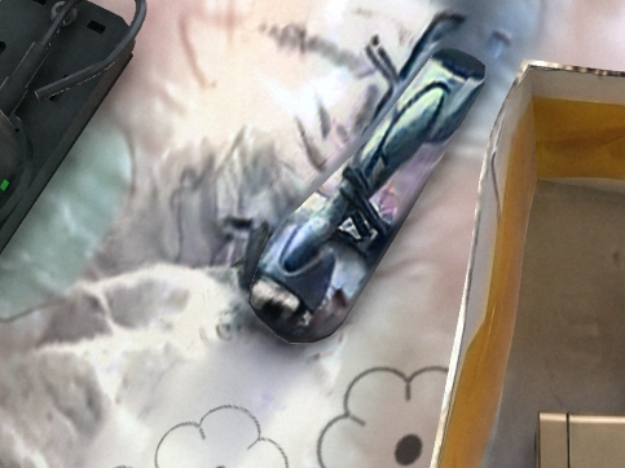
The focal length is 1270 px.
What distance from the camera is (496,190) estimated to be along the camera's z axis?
443mm

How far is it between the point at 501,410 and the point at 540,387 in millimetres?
19

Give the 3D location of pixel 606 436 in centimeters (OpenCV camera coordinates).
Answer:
(11.0, 7.6, 47.2)

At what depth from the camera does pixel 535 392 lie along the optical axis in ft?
1.734

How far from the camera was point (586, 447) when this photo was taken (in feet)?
1.548

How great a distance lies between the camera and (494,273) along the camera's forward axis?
44.0 centimetres

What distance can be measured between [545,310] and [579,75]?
129 mm

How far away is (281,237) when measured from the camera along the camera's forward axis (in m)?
0.560

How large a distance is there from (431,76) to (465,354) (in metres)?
0.192

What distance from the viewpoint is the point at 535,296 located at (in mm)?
542

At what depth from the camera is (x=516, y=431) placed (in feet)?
1.720

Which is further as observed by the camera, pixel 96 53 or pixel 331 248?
pixel 96 53

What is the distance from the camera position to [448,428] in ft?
1.352

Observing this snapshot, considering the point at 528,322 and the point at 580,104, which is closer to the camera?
the point at 580,104

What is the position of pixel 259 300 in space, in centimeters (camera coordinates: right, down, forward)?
(-2.3, 2.9, 55.0)

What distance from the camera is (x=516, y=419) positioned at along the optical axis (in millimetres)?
526

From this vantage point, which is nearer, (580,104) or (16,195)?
(580,104)

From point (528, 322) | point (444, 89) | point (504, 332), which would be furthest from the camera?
point (444, 89)

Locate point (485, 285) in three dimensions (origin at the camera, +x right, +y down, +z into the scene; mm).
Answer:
(59, 18, 433)

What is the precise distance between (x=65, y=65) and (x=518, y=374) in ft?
0.835

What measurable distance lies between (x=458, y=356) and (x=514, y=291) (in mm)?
58

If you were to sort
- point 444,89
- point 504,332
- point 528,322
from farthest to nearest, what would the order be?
1. point 444,89
2. point 528,322
3. point 504,332

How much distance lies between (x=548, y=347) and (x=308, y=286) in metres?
0.105
